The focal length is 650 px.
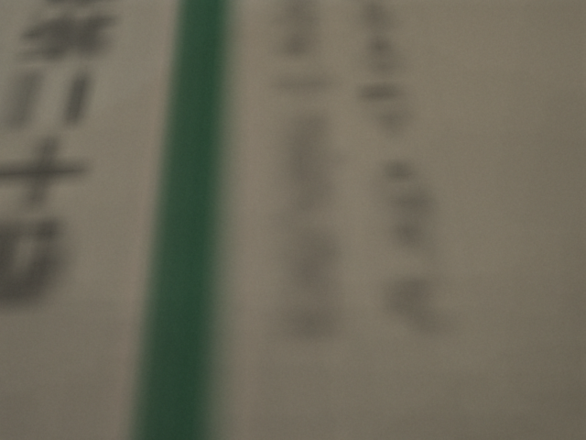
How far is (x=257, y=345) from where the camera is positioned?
0.150 ft

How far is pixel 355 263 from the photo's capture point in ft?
0.160

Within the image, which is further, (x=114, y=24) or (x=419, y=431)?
(x=114, y=24)

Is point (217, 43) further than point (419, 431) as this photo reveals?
Yes

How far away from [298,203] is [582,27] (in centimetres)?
3.4

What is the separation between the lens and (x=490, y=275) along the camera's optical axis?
48 millimetres

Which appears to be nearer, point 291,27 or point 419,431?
point 419,431

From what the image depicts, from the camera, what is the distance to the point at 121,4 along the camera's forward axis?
2.70 inches

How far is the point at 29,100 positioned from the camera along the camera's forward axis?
6.1cm

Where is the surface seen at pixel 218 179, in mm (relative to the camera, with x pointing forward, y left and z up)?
(54, 6, 3)

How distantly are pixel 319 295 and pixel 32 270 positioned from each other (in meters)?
0.022

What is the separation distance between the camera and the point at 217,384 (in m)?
0.044

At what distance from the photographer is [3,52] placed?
0.065m

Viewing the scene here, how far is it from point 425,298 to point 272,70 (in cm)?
2.7

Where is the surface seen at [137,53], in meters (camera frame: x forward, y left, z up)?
(0.064, 0.015, 0.016)

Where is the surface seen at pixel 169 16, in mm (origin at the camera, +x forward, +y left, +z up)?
(67, 13, 21)

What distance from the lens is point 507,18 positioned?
0.063 meters

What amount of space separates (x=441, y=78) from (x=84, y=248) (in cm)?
3.5

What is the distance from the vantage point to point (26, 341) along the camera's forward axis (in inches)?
1.85

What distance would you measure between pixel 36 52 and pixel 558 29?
51mm
